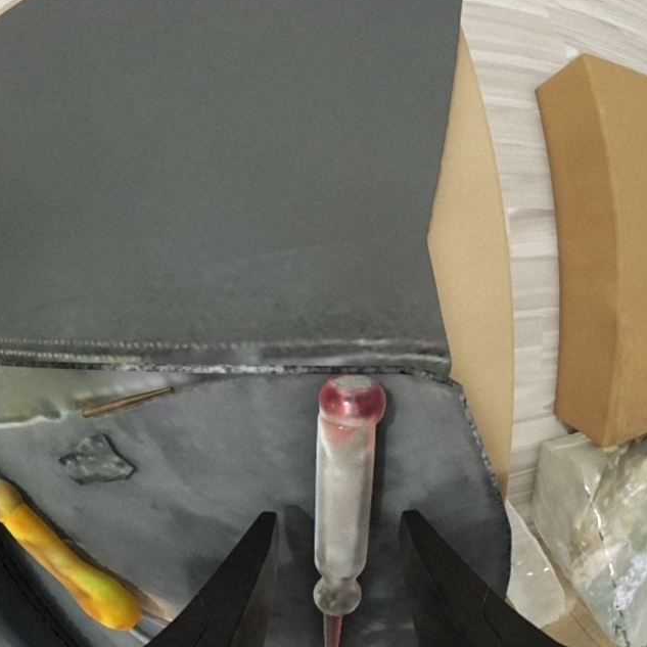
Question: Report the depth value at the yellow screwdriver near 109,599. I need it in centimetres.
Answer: Around 9.8 centimetres.

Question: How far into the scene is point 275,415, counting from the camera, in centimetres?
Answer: Around 9.6 centimetres.

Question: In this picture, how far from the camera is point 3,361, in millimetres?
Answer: Around 95 millimetres.

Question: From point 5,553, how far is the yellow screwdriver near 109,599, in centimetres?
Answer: Around 7.5 centimetres.

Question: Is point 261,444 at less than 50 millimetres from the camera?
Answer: No.

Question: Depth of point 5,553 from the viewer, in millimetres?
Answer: Around 108 millimetres.

